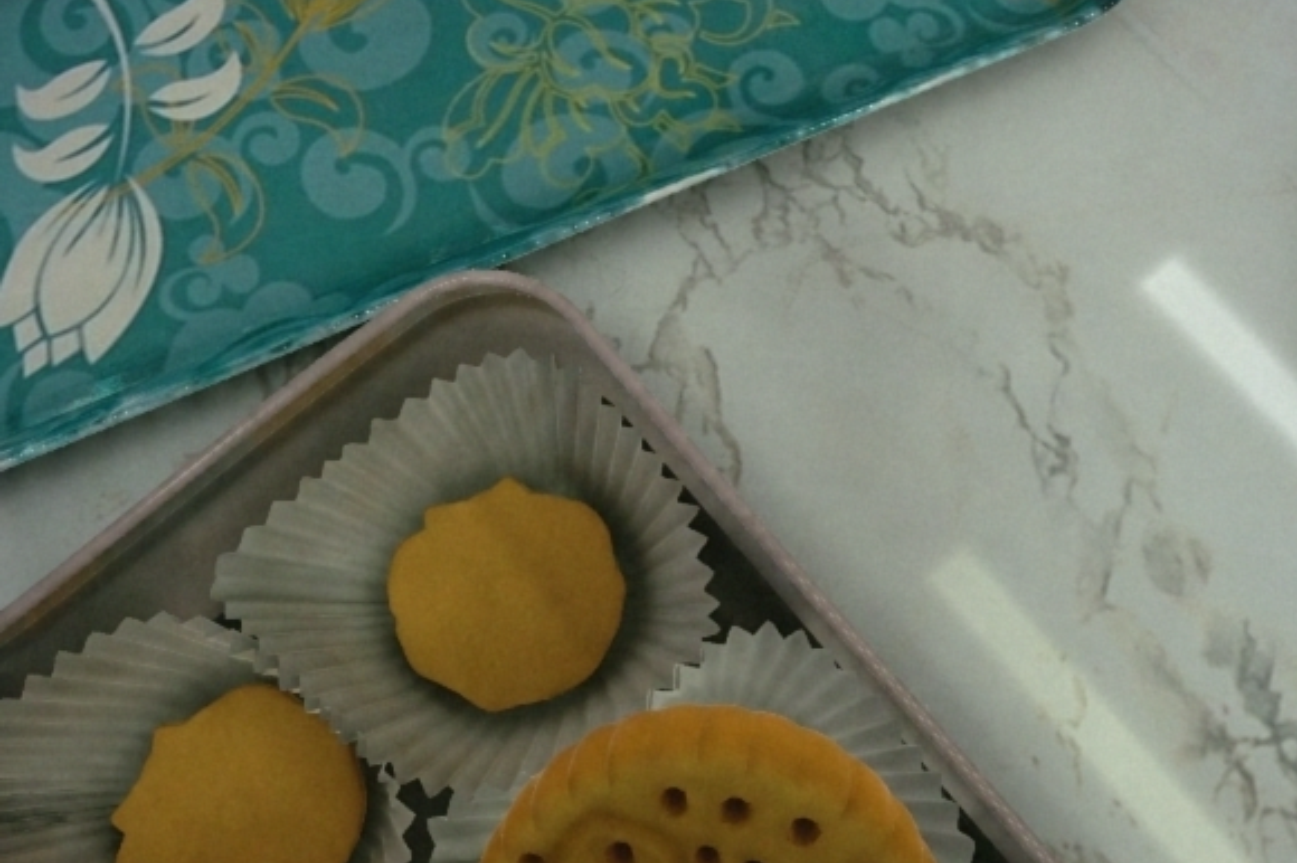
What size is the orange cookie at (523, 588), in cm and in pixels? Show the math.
Real size ≈ 4.1 cm
Edges: (398, 637), (612, 555)
Size in the image = sqrt((612 - 398)^2 + (637 - 555)^2) = 229 px
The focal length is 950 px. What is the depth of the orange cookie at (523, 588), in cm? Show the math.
Depth = focal length * real size / size in the image = 950 * 4.1 / 229 = 17.0 cm
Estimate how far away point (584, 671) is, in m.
0.166
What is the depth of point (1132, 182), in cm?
20.6
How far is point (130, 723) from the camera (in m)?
0.169
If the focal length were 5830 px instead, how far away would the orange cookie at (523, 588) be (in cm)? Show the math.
Depth = focal length * real size / size in the image = 5830 * 4.1 / 229 = 104.4 cm
